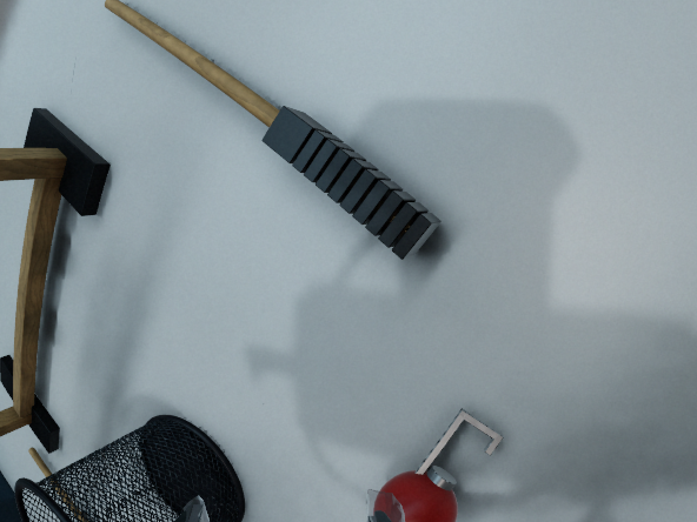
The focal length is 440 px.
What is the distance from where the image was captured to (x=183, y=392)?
22.0 cm

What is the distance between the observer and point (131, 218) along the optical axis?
21.9 centimetres

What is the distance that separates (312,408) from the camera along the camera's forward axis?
0.186 metres

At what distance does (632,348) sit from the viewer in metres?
0.130

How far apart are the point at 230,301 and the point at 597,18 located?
19.2 cm

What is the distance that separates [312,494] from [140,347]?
12.8 cm

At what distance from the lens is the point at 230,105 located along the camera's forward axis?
183 millimetres

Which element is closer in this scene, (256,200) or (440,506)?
(440,506)

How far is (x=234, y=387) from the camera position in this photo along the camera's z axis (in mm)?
204

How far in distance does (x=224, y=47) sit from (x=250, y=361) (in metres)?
0.148

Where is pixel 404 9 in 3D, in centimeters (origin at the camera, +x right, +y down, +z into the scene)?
(2.1, -9.6, 14.7)

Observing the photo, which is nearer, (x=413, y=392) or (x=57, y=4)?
(x=413, y=392)

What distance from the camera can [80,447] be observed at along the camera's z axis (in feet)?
0.949

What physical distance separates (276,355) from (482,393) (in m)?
0.091

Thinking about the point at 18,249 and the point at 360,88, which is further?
the point at 18,249

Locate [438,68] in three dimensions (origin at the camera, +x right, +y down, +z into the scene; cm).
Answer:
(3.2, -7.0, 14.6)

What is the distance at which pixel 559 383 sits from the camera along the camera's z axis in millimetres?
142
